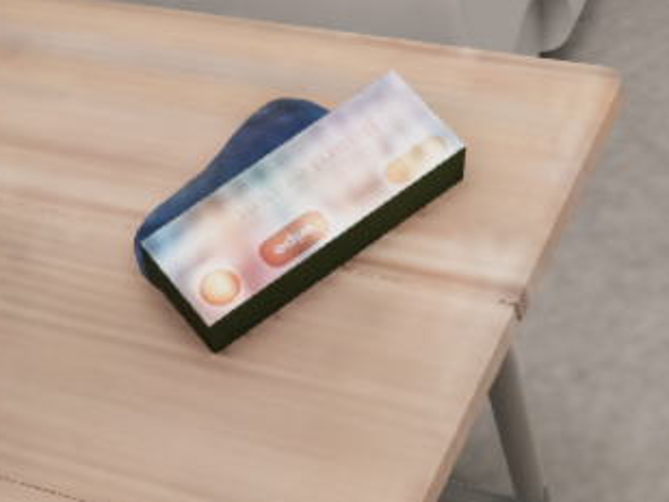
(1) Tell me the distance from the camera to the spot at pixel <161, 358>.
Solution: Around 84.1 cm.
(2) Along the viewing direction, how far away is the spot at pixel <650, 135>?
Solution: Around 148.0 cm.
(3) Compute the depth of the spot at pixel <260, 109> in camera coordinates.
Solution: Around 90.6 cm.
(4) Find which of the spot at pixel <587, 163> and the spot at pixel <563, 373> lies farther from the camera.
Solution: The spot at pixel <563, 373>.
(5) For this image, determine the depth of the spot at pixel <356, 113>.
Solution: Around 85.4 cm.
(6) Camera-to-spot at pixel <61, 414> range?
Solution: Around 83.2 cm.
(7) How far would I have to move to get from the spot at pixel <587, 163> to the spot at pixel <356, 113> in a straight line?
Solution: Around 10.9 cm.
